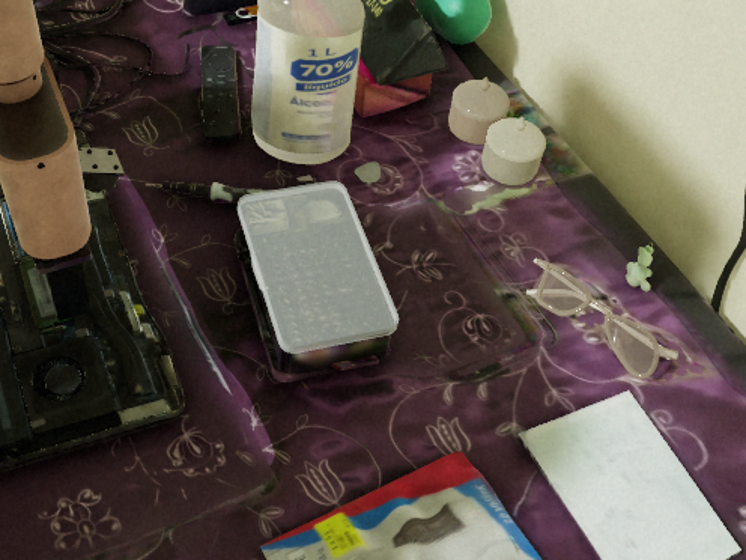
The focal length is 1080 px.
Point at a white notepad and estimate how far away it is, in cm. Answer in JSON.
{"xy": [667, 538], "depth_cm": 75.1}
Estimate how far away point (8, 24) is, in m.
0.646
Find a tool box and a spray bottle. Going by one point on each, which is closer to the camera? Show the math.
Tool box: pixel (334, 274), depth ≈ 84.3 cm
Spray bottle: pixel (307, 121), depth ≈ 95.7 cm
Comparison: 84.3 < 95.7
Closer: tool box
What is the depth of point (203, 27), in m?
1.134
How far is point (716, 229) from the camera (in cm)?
90.9
